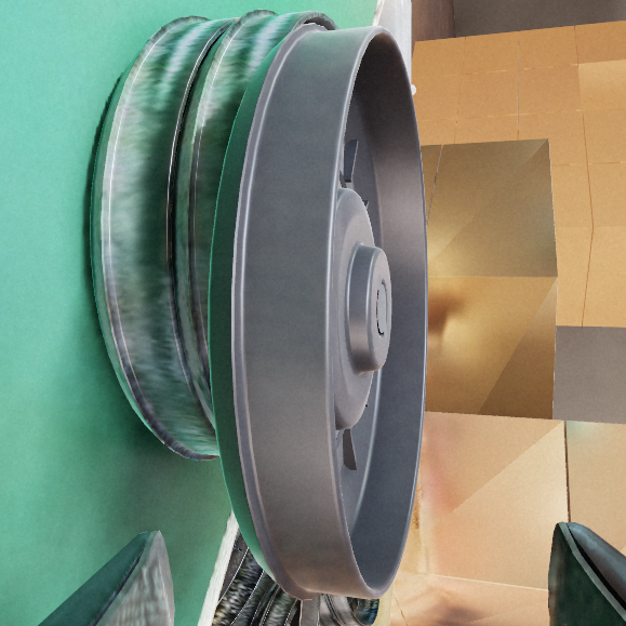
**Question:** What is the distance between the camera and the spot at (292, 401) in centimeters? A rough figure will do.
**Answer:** 11

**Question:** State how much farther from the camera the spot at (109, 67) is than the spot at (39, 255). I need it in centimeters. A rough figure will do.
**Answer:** 2

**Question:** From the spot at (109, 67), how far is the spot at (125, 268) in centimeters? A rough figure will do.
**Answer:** 6

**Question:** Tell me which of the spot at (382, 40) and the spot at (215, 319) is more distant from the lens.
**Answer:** spot at (382, 40)

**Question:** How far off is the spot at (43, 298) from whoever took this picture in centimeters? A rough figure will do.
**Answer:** 15

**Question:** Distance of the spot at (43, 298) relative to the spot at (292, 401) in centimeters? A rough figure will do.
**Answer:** 7

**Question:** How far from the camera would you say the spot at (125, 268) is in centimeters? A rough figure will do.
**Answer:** 16

